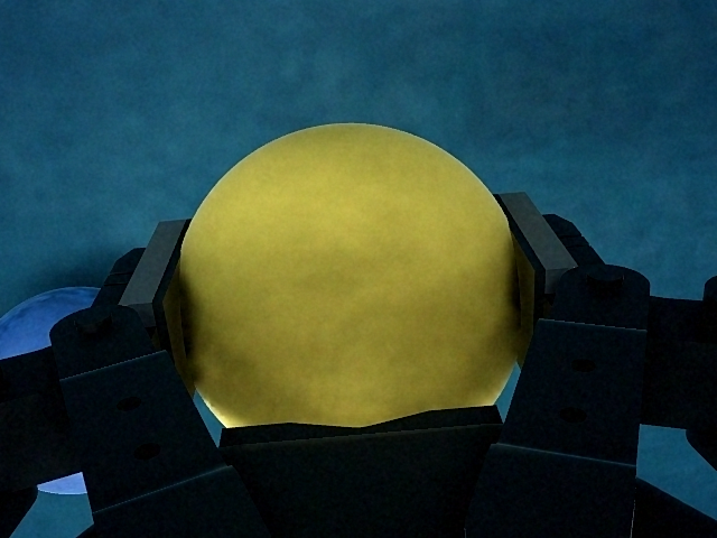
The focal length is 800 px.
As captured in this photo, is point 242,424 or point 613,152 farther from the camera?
point 613,152

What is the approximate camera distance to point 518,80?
0.243 m

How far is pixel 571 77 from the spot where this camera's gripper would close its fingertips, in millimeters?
127

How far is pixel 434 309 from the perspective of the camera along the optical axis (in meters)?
0.115

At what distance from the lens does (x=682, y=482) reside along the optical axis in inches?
12.40

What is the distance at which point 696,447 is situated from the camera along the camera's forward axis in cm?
11.4

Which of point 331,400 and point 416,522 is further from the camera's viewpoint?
point 331,400

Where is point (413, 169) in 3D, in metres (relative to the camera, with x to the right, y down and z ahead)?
(0.009, -0.015, 0.122)

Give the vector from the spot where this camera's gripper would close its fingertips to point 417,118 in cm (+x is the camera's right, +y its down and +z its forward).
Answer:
(2.0, -4.5, 9.4)

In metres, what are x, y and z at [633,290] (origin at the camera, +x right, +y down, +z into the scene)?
(0.037, 0.003, 0.108)

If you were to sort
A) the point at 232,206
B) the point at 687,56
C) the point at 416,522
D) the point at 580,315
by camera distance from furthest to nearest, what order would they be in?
1. the point at 687,56
2. the point at 232,206
3. the point at 580,315
4. the point at 416,522

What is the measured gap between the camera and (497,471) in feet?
0.215

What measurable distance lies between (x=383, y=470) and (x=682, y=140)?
211mm

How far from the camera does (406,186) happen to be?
119 mm

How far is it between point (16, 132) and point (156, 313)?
15.2 centimetres

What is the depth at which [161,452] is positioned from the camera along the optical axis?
75mm

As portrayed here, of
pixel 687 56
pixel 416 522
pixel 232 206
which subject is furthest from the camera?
pixel 687 56

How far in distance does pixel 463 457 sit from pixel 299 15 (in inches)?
7.07

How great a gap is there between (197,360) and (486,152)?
15.2 cm

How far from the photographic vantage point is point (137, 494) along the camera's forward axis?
70 mm

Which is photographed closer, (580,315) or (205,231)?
(580,315)

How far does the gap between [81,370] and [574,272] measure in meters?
0.068

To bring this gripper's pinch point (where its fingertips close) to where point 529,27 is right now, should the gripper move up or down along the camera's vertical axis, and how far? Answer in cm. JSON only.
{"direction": "up", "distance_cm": 7.0}

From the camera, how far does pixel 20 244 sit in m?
0.257

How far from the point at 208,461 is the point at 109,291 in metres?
0.065

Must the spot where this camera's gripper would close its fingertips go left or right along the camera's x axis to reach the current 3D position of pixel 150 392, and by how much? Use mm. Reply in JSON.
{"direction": "left", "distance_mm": 20}

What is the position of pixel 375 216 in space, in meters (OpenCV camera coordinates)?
(0.003, -0.008, 0.115)
